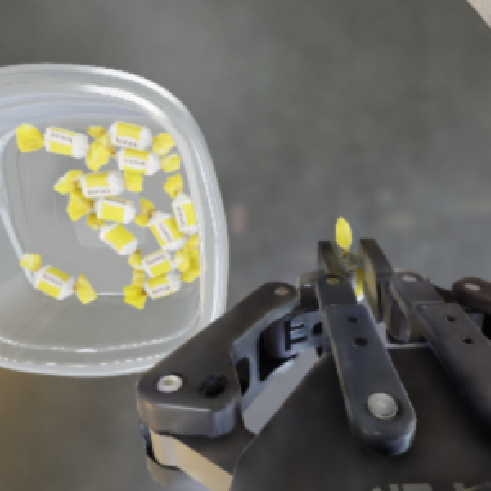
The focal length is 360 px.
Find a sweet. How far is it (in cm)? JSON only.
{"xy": [66, 184], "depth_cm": 22.9}
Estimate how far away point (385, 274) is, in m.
0.132
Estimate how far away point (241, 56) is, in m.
0.217
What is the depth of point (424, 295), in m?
0.113
